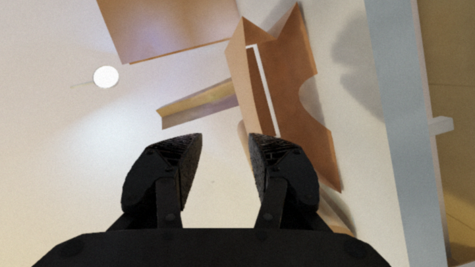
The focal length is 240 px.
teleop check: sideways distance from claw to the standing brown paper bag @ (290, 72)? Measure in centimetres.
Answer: 8.7 cm right
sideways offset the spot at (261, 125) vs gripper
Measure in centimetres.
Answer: 7.1 cm right
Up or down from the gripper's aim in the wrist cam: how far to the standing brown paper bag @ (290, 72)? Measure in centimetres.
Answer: 3.6 cm up
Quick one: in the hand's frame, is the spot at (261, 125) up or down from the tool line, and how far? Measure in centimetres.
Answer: 9.8 cm down
